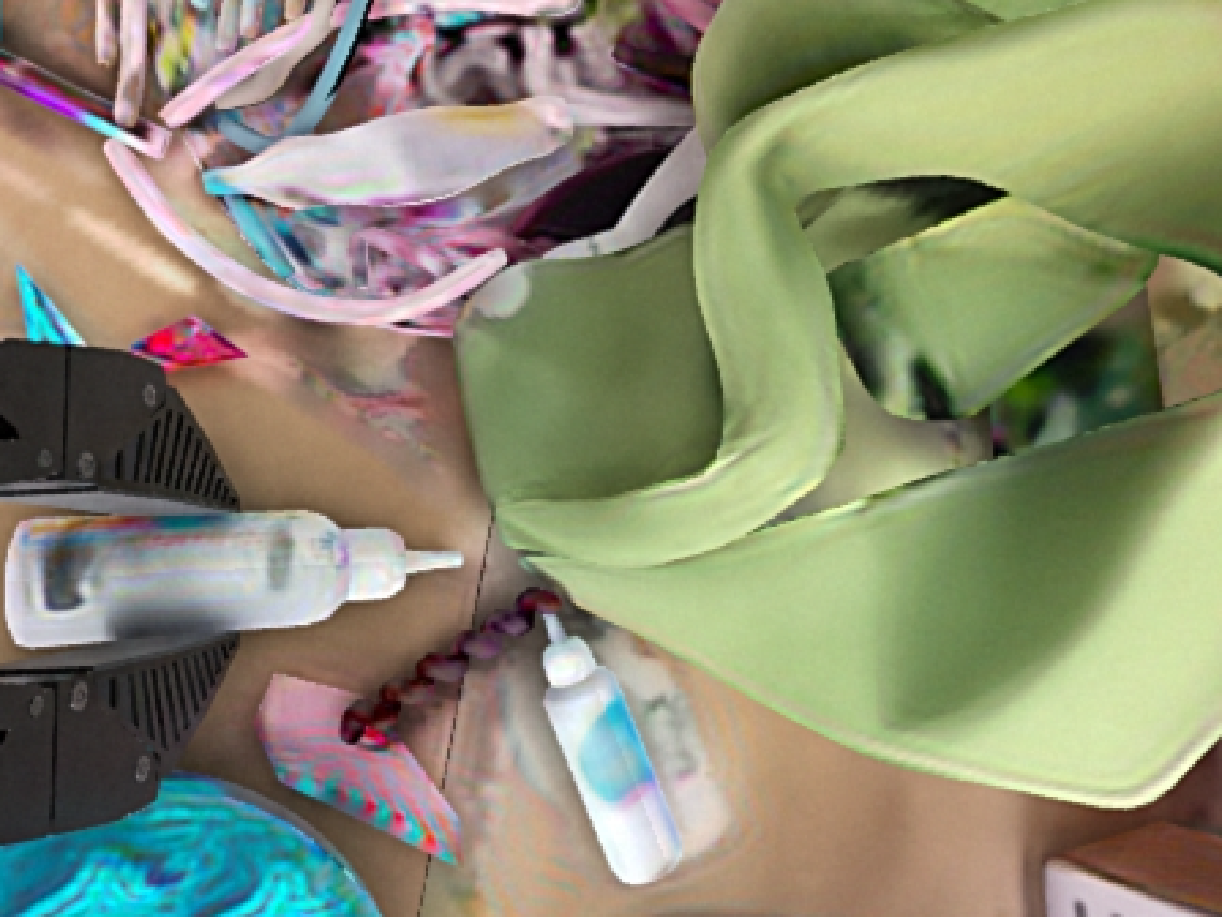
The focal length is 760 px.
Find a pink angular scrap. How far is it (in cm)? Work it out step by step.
Position in the image: (375, 798)
Endpoints: (259, 708), (444, 797)
Span in the image = √((444 - 259)² + (797 - 708)²) = 205 px
True span ≈ 6.2 cm
Depth = focal length × true span / span in the image = 760 × 6.2 / 205 = 23.0 cm
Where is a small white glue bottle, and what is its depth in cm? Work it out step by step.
Position in the image: (582, 713)
Endpoints: (576, 682), (656, 878)
Span in the image = √((656 - 576)² + (878 - 682)²) = 212 px
True span ≈ 6.3 cm
Depth = focal length × true span / span in the image = 760 × 6.3 / 212 = 22.6 cm
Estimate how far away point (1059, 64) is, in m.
0.122
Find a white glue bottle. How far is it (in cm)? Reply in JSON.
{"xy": [252, 579], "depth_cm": 18.9}
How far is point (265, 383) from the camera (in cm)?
22.8
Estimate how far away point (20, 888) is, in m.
0.164
